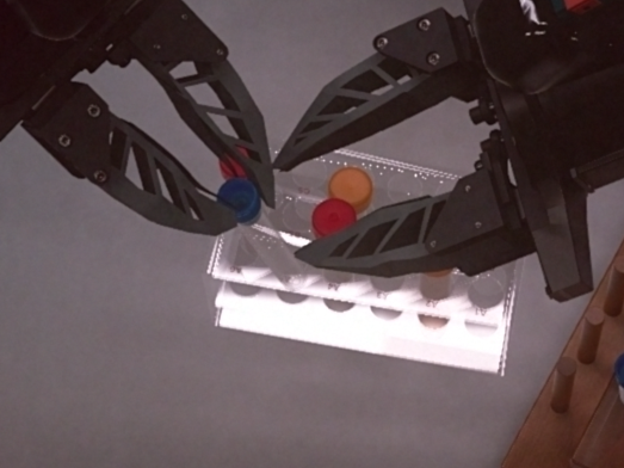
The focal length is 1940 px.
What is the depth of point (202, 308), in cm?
100.2
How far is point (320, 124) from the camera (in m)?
0.785
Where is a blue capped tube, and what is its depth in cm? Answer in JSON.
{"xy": [267, 246], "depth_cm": 79.6}
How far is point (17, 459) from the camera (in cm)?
96.9
